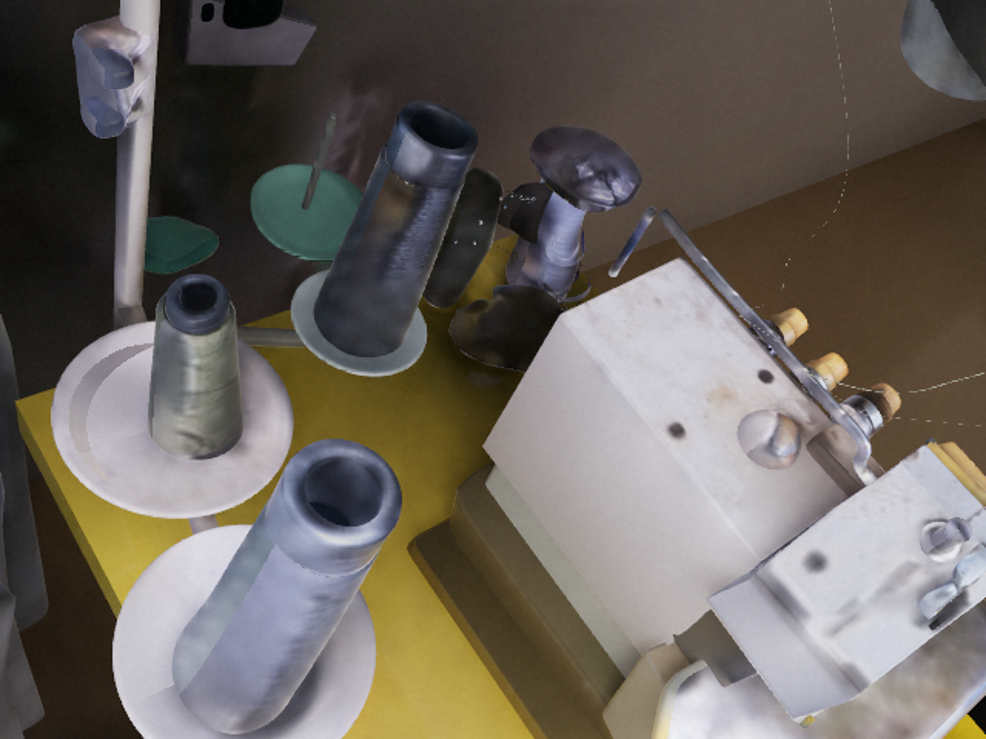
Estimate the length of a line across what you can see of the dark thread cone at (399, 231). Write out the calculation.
Actual size ≈ 5.2 cm
Edges: (356, 212), (438, 248)
Size in pixels = √((438 − 356)² + (248 − 212)²) = 90 px
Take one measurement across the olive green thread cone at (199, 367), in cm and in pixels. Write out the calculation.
Actual size ≈ 4.2 cm
Edges: (150, 367), (238, 367)
Size in pixels = 238 − 150 = 88 px
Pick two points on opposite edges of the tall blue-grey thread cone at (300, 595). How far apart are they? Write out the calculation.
Actual size ≈ 4.8 cm
Edges: (235, 554), (340, 620)
Size in pixels = √((340 − 235)² + (620 − 554)²) = 124 px
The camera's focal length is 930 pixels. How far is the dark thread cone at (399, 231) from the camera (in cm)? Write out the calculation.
Distance = focal length × actual size ÷ size in pixels = 930 × 5.2 ÷ 90 = 53.7 cm
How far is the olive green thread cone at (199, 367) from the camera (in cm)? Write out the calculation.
Distance = focal length × actual size ÷ size in pixels = 930 × 4.2 ÷ 88 = 44.4 cm
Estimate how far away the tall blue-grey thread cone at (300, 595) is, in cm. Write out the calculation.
Distance = focal length × actual size ÷ size in pixels = 930 × 4.8 ÷ 124 = 36.0 cm
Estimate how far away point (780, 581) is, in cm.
42.1
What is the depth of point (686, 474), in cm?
45.8
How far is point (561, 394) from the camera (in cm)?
52.1
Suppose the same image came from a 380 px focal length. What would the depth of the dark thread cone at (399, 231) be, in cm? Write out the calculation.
Distance = focal length × actual size ÷ size in pixels = 380 × 5.2 ÷ 90 = 22.0 cm
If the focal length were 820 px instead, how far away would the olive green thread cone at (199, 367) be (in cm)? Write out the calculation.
Distance = focal length × actual size ÷ size in pixels = 820 × 4.2 ÷ 88 = 39.1 cm
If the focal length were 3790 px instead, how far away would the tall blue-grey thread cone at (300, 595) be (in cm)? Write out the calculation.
Distance = focal length × actual size ÷ size in pixels = 3790 × 4.8 ÷ 124 = 146.7 cm
